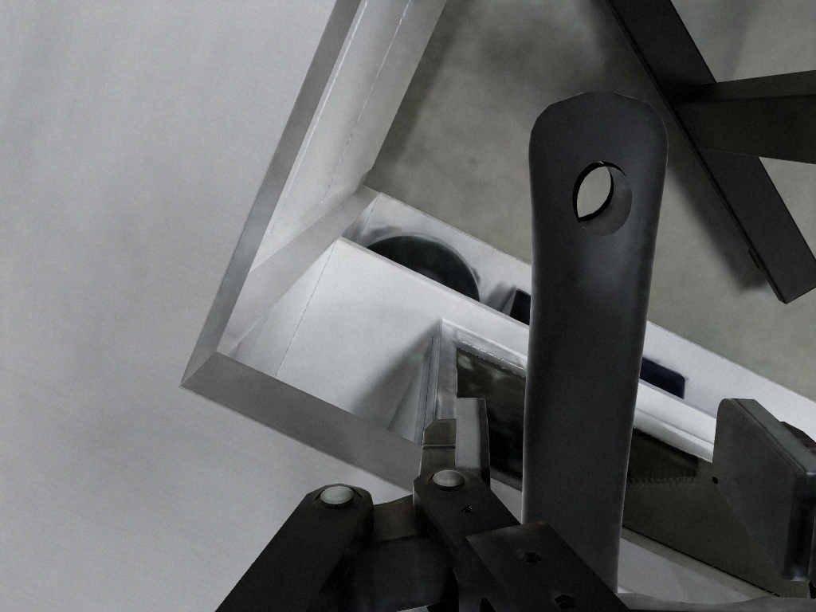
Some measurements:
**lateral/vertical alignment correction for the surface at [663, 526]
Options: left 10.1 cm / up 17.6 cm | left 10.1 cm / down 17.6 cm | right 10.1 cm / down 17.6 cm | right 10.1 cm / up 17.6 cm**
right 10.1 cm / down 17.6 cm

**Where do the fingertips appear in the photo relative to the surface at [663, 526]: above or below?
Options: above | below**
above

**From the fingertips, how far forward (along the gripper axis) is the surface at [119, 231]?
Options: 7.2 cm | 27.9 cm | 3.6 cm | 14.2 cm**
7.2 cm

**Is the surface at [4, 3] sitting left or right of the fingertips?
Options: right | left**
left

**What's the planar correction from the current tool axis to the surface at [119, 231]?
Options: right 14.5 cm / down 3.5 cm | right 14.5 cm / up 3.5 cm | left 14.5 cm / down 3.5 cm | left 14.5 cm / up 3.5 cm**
left 14.5 cm / up 3.5 cm

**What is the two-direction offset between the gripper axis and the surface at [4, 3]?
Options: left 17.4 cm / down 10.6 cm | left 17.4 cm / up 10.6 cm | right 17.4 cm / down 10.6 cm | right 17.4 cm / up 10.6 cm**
left 17.4 cm / up 10.6 cm

